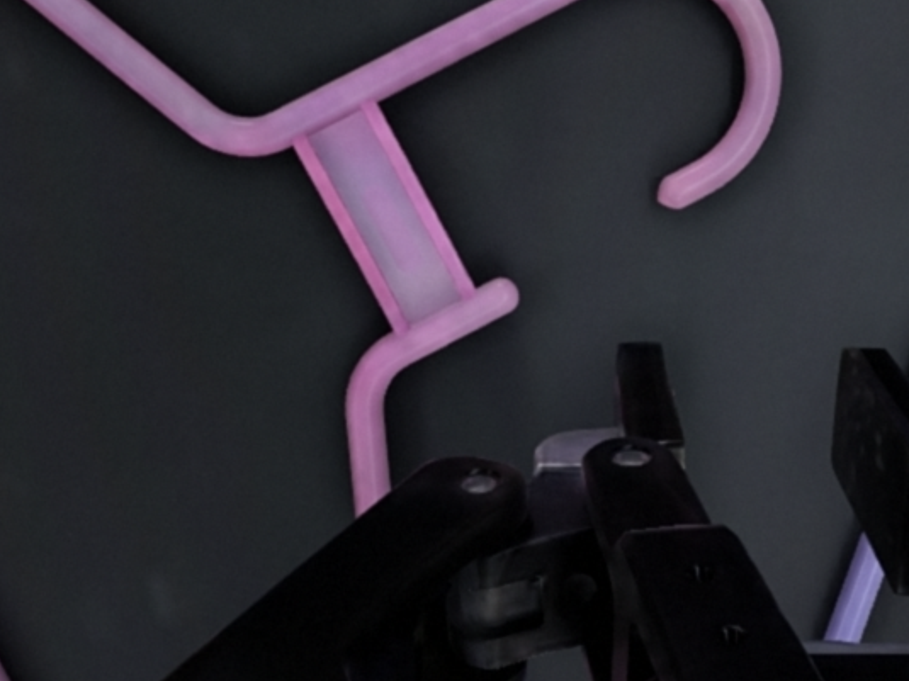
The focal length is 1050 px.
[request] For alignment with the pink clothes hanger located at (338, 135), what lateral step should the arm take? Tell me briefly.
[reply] Just about 2.9 in left.
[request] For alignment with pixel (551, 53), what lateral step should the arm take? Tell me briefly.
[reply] Just about 1.3 in left.
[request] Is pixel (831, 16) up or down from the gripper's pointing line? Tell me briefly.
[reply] It's up.
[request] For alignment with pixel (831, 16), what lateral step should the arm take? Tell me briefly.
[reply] Just about 1.0 in right.
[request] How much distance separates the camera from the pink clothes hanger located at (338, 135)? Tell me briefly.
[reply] Depth: 8.0 in.
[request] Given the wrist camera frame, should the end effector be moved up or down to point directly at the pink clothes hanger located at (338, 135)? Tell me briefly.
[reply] In the picture, up.
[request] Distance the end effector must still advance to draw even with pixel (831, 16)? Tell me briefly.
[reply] 2.5 in or so.
